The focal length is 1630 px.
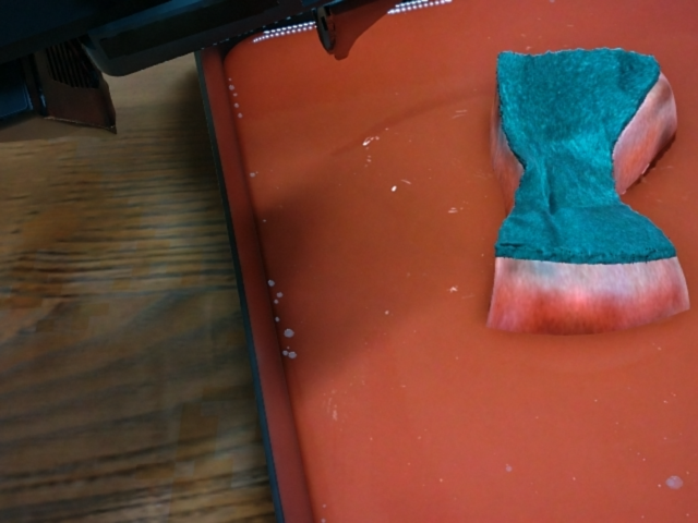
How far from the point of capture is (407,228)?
0.46 meters

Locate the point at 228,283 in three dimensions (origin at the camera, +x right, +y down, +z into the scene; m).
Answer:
(-0.034, 0.006, 0.460)

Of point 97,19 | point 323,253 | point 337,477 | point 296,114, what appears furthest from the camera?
point 296,114

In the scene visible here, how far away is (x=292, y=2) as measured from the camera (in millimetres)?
338

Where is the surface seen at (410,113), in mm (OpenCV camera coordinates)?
(19, -45, 491)

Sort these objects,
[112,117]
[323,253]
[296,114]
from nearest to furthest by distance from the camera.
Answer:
[112,117] < [323,253] < [296,114]

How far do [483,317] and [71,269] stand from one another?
125 mm

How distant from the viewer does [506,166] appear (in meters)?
0.46

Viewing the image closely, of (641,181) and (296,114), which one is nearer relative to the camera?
(641,181)

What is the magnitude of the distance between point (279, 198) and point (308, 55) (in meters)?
0.07

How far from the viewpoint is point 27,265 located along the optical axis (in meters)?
0.48

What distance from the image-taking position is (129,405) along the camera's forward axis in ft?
1.41

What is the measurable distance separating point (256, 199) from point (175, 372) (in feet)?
0.20

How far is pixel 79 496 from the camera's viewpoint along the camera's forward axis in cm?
41.0

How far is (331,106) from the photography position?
499 mm

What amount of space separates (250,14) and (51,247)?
16.5 centimetres

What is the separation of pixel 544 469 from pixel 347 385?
57mm

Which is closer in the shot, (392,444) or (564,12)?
(392,444)

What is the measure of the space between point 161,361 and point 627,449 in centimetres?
13.0

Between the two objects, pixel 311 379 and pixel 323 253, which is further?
pixel 323 253

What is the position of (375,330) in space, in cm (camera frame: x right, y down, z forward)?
(0.7, 1.8, 42.7)

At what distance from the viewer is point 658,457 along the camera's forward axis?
386 millimetres

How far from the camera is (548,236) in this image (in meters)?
0.41
